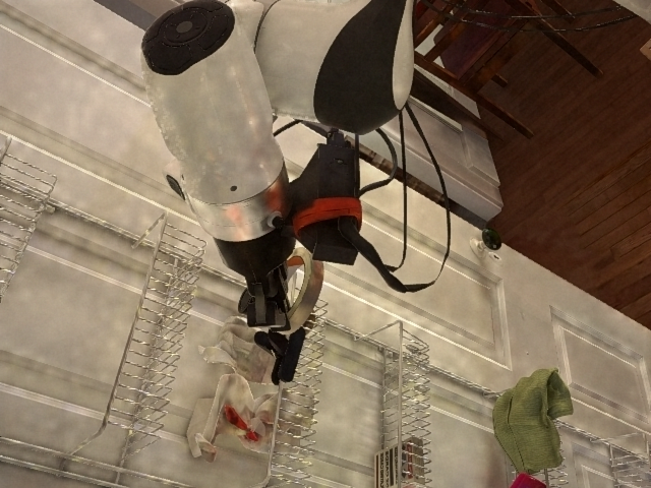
Camera distance of the black clip at (287, 368)? (Unit: m) -> approx. 0.76 meters
Is the chair at (449, 35) more in the foreground than the spot at (527, 356)? -> no
Next: the spot at (582, 332) or the green cloth at (522, 437), which is closer to the camera? -> the green cloth at (522, 437)
Would you say the spot at (194, 442) or the spot at (482, 299) is farther from the camera? -> the spot at (482, 299)
